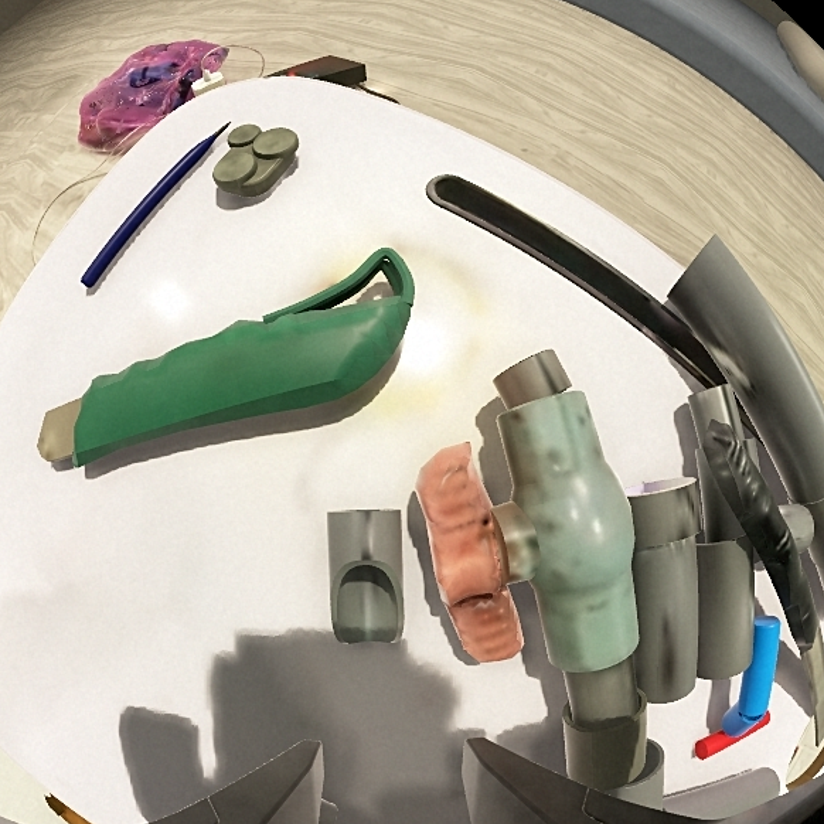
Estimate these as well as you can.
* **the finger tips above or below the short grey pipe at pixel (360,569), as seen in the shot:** below
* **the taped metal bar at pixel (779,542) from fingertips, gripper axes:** 13.8 centimetres right; 4.0 centimetres up; 1.8 centimetres forward
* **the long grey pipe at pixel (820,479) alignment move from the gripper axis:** 18.5 centimetres right; 6.2 centimetres up
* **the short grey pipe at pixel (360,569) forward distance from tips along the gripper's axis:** 5.9 centimetres
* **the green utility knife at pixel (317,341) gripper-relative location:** 2.2 centimetres left; 10.8 centimetres up; 3.9 centimetres forward
